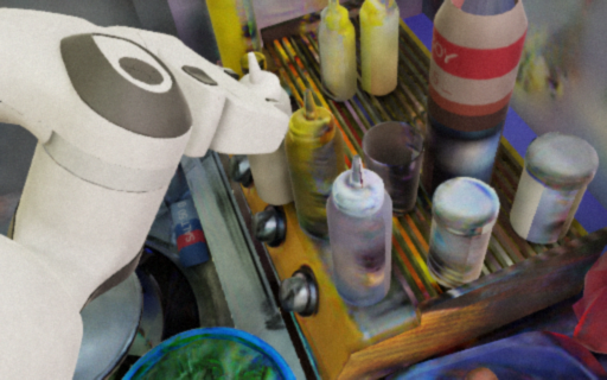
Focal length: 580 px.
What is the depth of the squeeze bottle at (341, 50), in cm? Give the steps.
True span ≈ 5.1 cm
Endpoints: (317, 51), (355, 50)
Apparent span = √((355 − 317)² + (51 − 50)²) = 38 px
Depth = focal length × true span / apparent span = 580 × 5.1 / 38 = 77.8 cm
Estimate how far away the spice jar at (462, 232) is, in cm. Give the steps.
True span ≈ 5.9 cm
Endpoints: (430, 230), (490, 235)
Apparent span = √((490 − 430)² + (235 − 230)²) = 60 px
Depth = focal length × true span / apparent span = 580 × 5.9 / 60 = 57.0 cm
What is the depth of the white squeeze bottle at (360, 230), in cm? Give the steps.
True span ≈ 6.2 cm
Endpoints: (328, 230), (392, 230)
Apparent span = 392 − 328 = 64 px
Depth = focal length × true span / apparent span = 580 × 6.2 / 64 = 56.2 cm
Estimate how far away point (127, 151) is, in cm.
37.6
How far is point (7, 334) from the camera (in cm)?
18.6
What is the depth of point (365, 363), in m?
0.659
